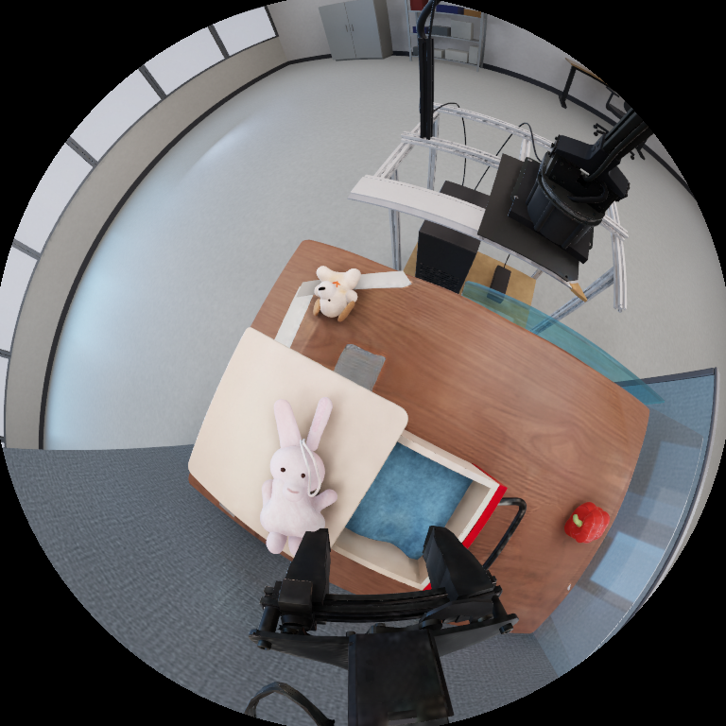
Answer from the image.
Q: How far ahead along the tool axis is the puppy doll at (332,306) from the TCP in mm? Return JSON.
A: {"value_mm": 178}
Q: How much more must the gripper move forward for its fingers to be level with the pink rabbit doll at (290,477) in mm? Return JSON.
A: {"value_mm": 35}
Q: Could you say whether the surface at (369,559) or the red pepper is closer to the end effector tips? Return JSON.
A: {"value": "surface at (369,559)"}
